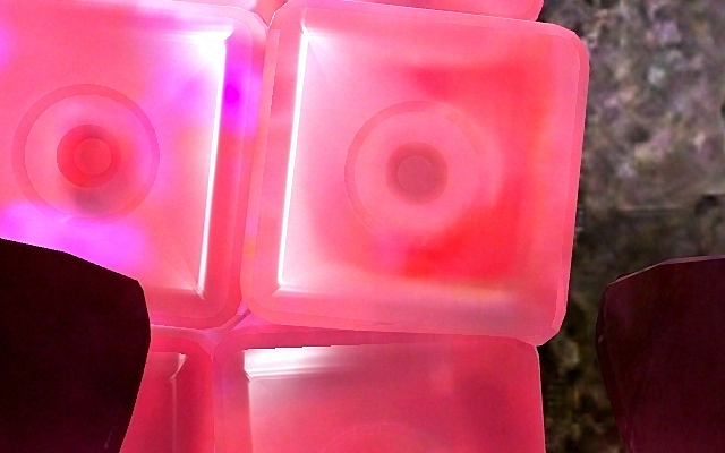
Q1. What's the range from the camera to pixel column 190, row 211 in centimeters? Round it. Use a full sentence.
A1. As far as I can tell, pixel column 190, row 211 is 14 centimetres from the camera.

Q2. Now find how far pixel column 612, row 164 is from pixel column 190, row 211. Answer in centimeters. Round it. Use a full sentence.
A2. Measured in 3D, the distance from pixel column 190, row 211 to pixel column 612, row 164 is 15 centimetres.

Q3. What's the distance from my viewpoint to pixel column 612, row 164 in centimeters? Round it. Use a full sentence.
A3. Looking through the camera, pixel column 612, row 164 is about 24 centimetres away.

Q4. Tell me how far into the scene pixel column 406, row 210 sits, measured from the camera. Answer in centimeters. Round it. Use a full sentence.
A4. From the viewpoint of this photo, pixel column 406, row 210 is 14 centimetres away.

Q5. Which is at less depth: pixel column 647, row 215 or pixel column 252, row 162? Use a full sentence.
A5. Of pixel column 252, row 162 and pixel column 647, row 215, the one nearer the lens is pixel column 252, row 162.

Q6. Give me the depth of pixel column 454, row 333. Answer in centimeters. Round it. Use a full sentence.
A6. The camera sees pixel column 454, row 333 at a depth of 14 centimetres.

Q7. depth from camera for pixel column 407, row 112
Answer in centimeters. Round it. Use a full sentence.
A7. The camera is separated from pixel column 407, row 112 by 14 centimetres.

